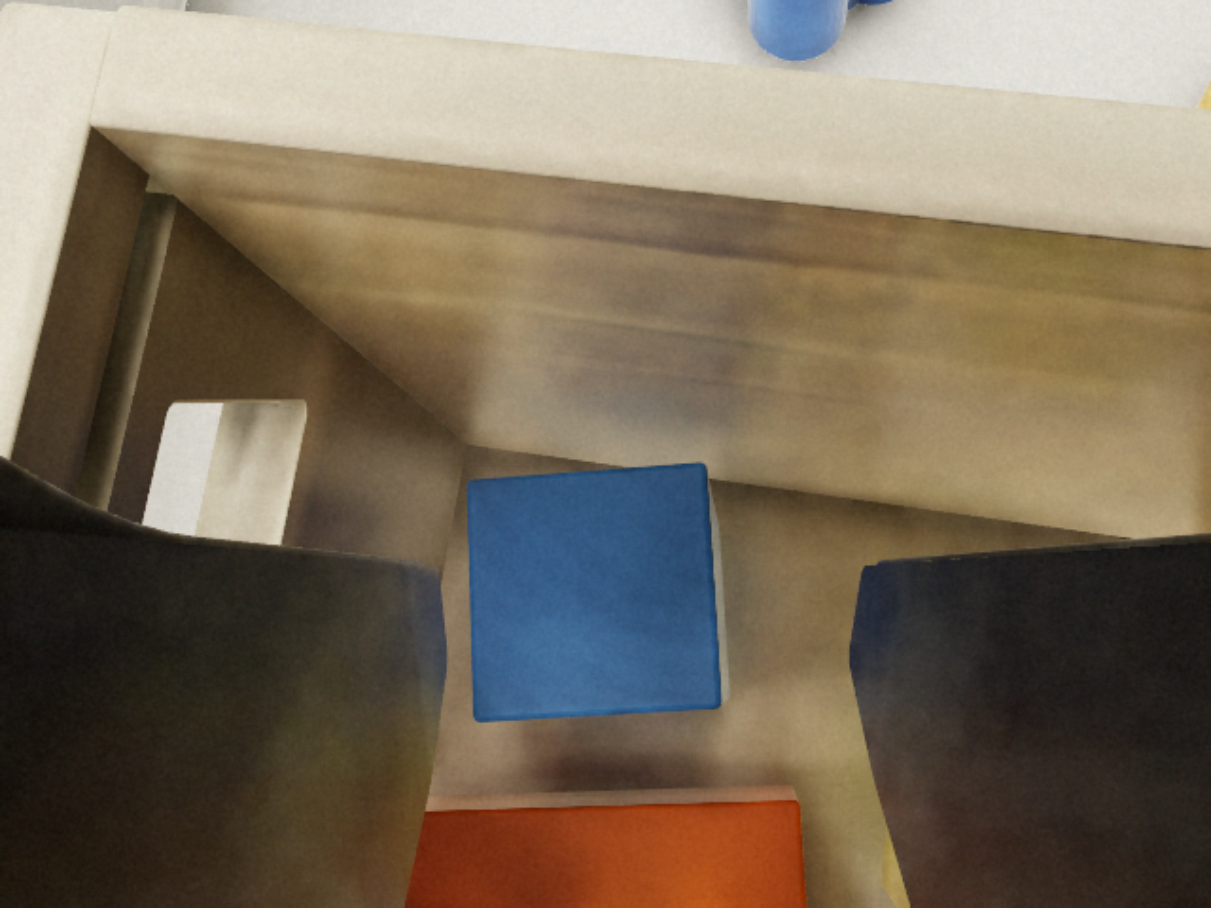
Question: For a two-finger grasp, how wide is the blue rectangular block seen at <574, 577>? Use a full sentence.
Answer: The real width of the blue rectangular block seen at <574, 577> is roughly 1.2 inches.

